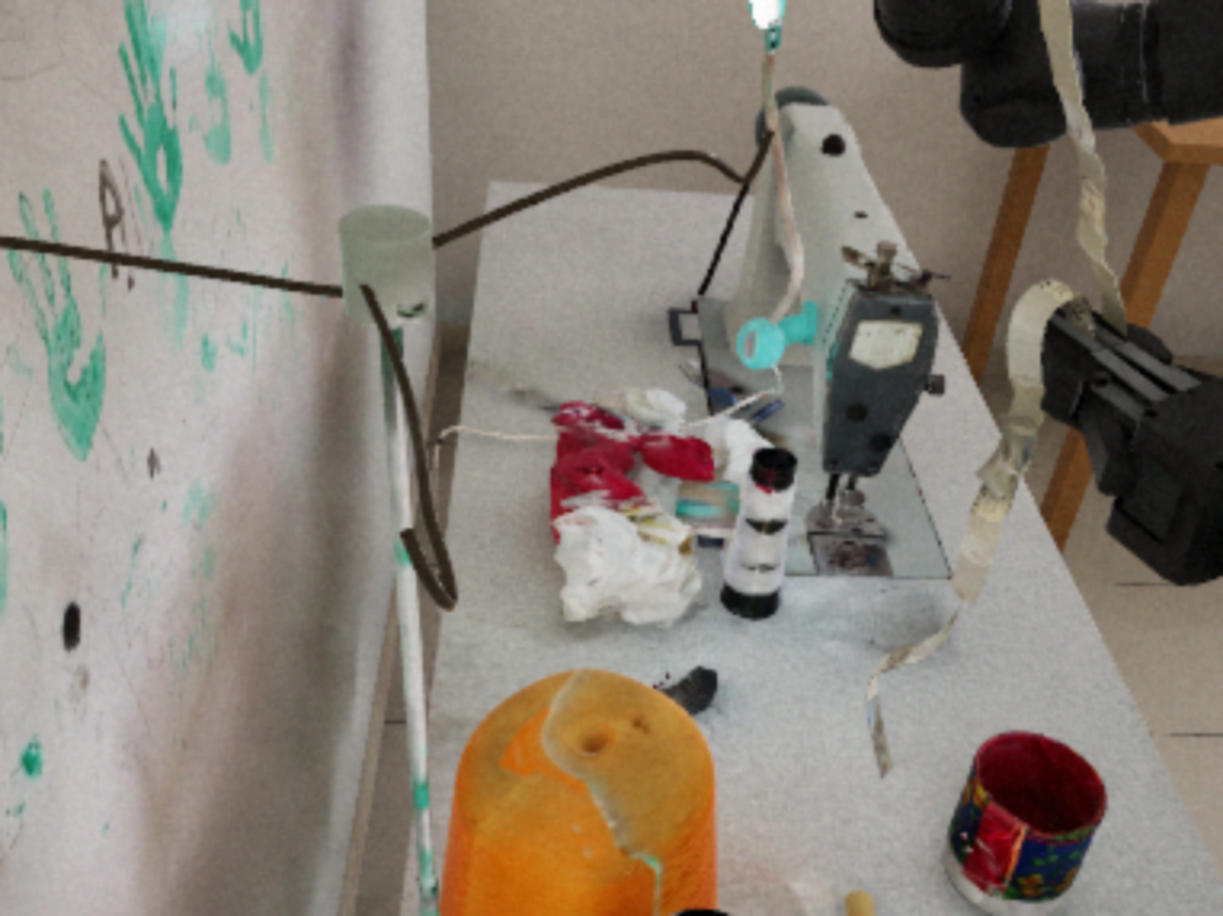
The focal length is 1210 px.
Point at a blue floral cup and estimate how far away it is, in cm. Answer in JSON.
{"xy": [1019, 853], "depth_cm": 71.2}
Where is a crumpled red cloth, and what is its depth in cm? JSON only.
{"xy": [590, 437], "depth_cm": 99.0}
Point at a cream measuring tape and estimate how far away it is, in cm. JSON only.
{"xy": [984, 530], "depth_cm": 54.2}
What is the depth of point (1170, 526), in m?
0.441
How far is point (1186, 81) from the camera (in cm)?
74.2
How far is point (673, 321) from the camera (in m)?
1.312
